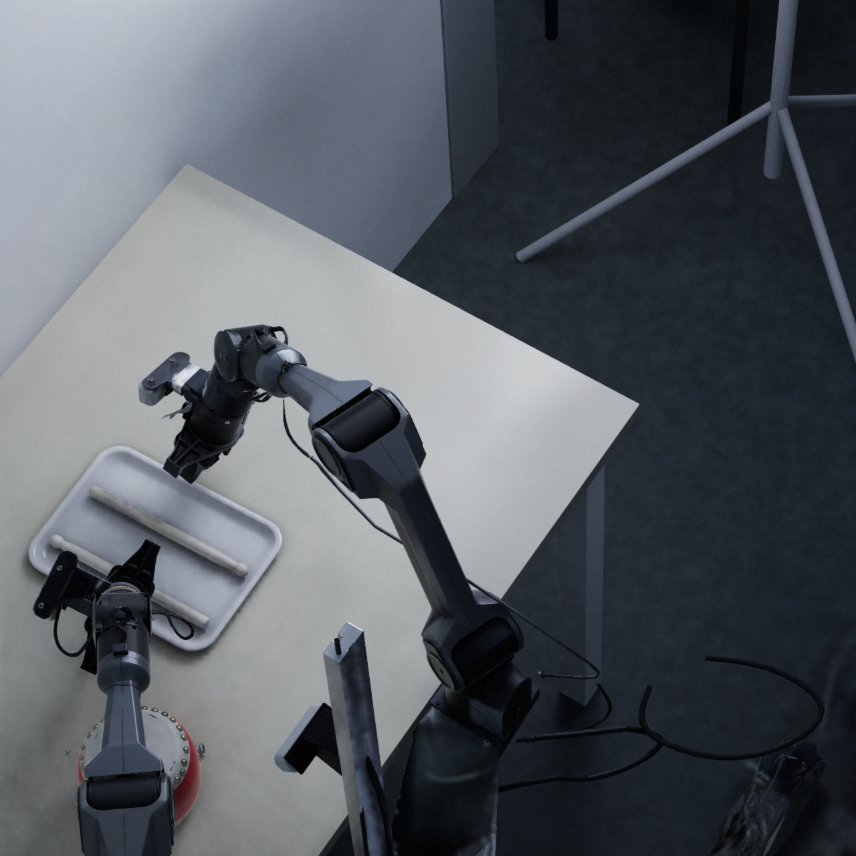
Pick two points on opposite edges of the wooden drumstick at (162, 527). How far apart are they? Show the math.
Physical span ≈ 22.8 cm
Edges: (89, 489), (248, 573)
Span in pixels = √((248 - 89)² + (573 - 489)²) = 180 px
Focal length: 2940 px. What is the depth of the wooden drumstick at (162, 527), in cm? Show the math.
Distance = focal length · physical span / span in pixels = 2940 · 22.8 / 180 = 372.4 cm
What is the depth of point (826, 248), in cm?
430.9
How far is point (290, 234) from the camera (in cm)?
376.1
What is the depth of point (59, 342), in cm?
369.1
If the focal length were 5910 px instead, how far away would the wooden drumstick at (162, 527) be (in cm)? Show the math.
Distance = focal length · physical span / span in pixels = 5910 · 22.8 / 180 = 748.6 cm
